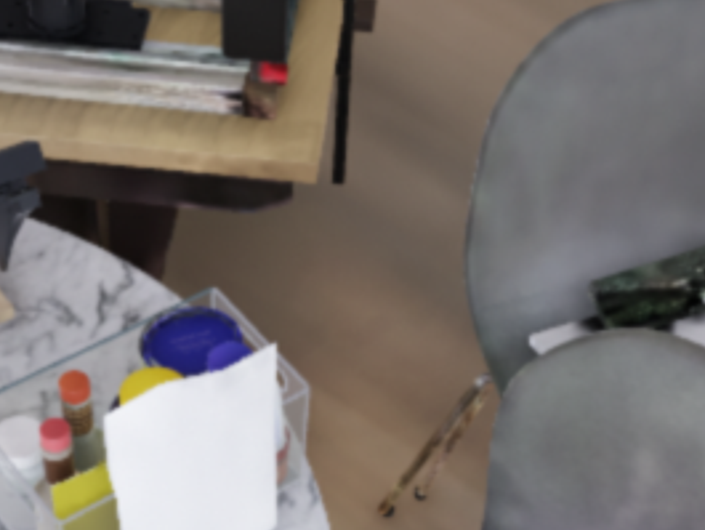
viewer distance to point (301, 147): 2.01 m.
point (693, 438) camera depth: 1.73 m.
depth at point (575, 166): 2.17 m.
